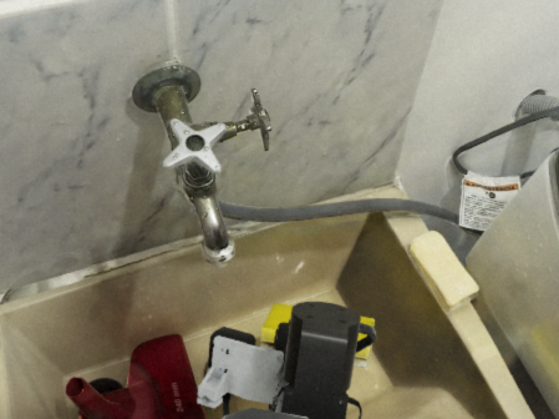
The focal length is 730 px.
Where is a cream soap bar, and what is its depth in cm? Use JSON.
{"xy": [446, 288], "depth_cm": 78.1}
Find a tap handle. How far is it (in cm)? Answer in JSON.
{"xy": [192, 144], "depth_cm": 50.8}
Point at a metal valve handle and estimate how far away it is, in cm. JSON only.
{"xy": [258, 121], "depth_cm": 58.5}
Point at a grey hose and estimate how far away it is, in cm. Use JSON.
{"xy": [354, 205], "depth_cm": 80.4}
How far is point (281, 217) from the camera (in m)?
0.764
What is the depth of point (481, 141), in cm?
84.5
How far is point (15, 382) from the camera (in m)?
0.752
